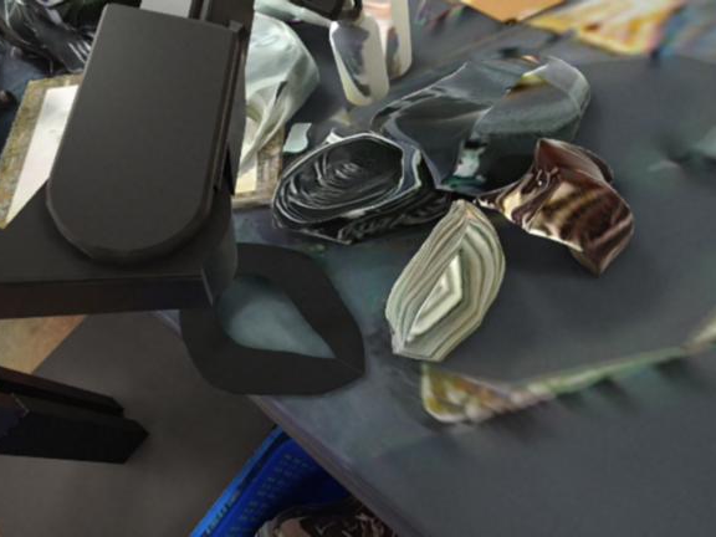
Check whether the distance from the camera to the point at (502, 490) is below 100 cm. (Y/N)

Y.

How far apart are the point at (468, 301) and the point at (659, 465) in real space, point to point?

Approx. 26.5 cm.

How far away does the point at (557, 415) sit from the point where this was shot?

Approx. 51.4 cm.

